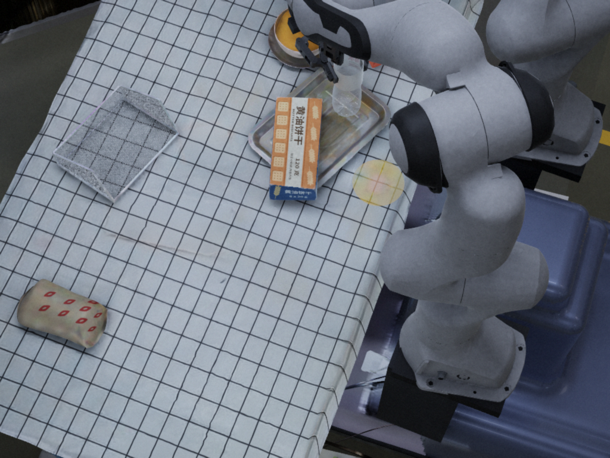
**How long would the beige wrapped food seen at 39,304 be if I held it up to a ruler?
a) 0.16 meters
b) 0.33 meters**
a) 0.16 meters

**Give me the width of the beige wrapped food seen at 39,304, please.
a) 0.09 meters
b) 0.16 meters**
a) 0.09 meters

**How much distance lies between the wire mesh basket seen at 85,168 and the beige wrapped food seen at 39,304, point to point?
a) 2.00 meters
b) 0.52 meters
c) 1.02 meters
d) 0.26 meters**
d) 0.26 meters

